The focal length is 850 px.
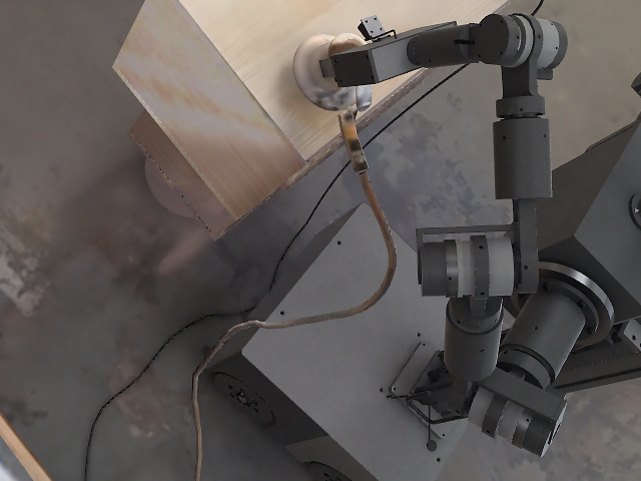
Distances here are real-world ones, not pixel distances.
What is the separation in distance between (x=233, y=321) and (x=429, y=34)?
1.40 meters

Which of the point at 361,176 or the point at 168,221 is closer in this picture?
the point at 361,176

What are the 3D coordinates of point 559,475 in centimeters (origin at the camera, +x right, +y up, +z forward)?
(74.5, -73.3, 264.6)

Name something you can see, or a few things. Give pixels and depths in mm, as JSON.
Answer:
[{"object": "shiny silver disc", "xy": [309, 57], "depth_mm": 1254}, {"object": "copper-brown hose", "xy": [383, 221], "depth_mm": 1232}]

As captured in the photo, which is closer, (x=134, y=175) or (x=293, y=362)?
(x=293, y=362)

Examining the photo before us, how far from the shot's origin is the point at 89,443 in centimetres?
205.4

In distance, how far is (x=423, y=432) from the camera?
6.855 ft

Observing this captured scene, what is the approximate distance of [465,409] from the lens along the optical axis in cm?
123.7

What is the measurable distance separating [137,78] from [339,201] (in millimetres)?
1182

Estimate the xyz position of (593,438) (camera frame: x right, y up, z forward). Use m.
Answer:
(0.885, -0.642, 2.750)

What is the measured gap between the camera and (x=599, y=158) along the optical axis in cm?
142.7

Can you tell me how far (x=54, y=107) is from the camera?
2275 mm

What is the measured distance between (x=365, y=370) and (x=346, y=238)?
334mm

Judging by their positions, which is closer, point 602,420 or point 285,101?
point 285,101

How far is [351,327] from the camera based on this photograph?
2.09 metres

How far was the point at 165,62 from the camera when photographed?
1.39 m

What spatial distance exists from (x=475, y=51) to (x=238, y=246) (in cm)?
146.8

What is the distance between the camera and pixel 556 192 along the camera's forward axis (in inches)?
57.89
